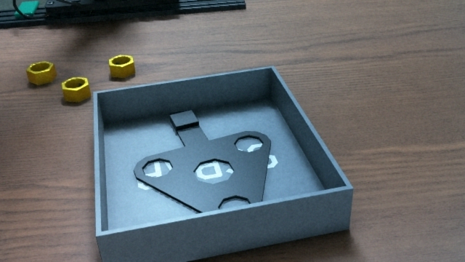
width (the hexagonal nut located at [118, 66]) (inches) = 1.2
depth reading for the gasket (inches) = 18.4
